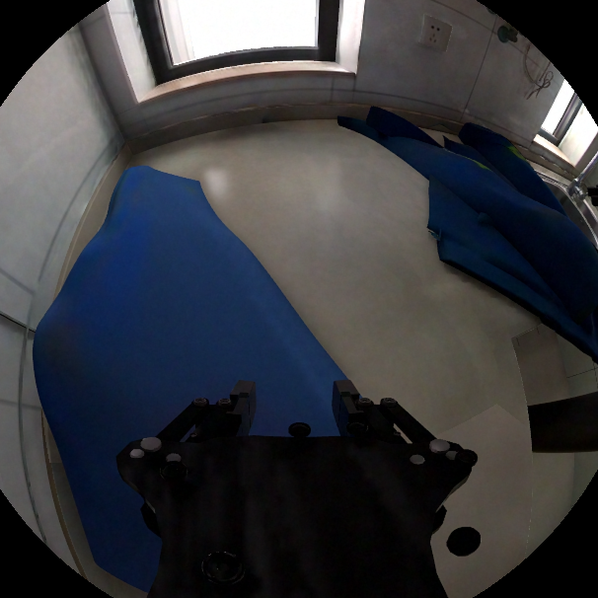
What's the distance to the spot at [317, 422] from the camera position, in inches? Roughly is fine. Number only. 7
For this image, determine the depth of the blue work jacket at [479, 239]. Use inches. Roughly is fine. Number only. 12
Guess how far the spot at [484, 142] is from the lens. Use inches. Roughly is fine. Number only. 15
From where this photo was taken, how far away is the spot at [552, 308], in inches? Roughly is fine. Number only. 10
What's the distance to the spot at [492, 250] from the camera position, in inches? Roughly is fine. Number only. 12
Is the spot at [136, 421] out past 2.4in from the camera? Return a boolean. true
